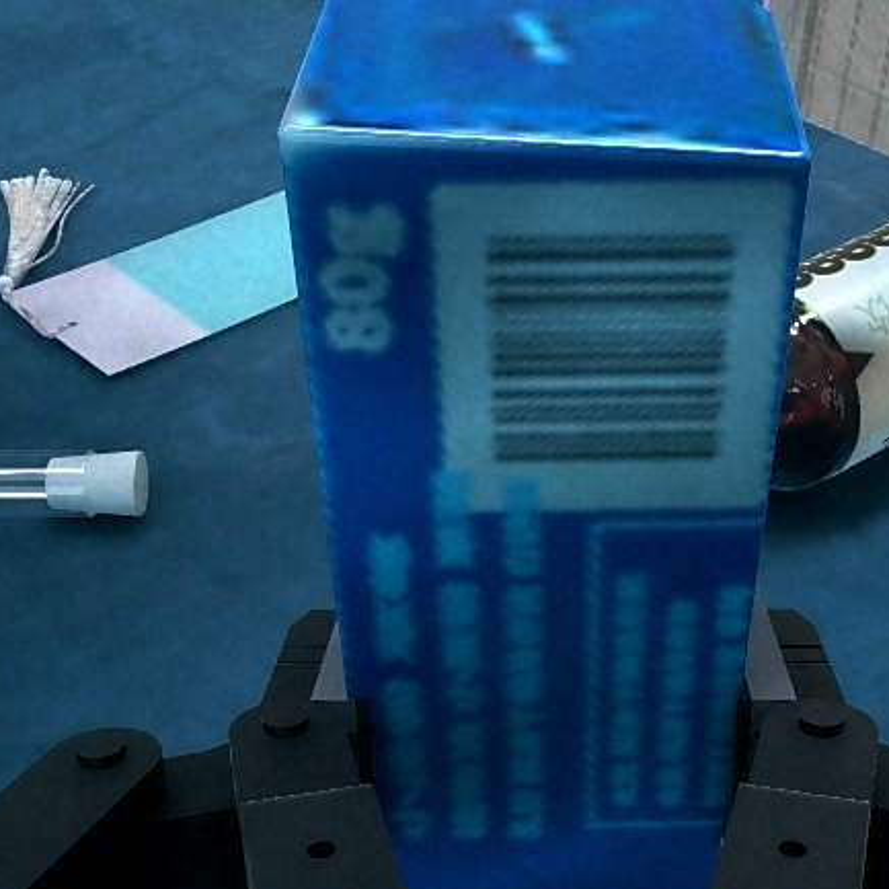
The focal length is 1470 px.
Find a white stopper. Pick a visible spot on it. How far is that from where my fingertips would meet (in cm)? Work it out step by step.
Where the fingertips would meet: pixel (551, 654), depth: about 19.6 cm
White stopper: pixel (122, 493), depth: about 43.9 cm
Ahead = object depth - fingertip depth = 43.9 - 19.6 = 24.3 cm
Right of the fingertips: about -12.6 cm
Down from the fingertips: about -2.1 cm
Total distance = sqrt(ahead^2 + right^2 + down^2) = sqrt(24.3^2 + (-12.6)^2 + (-2.1)^2) = 27.5 cm
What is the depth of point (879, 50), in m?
1.018
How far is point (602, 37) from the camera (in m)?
0.147
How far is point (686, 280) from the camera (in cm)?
13.5
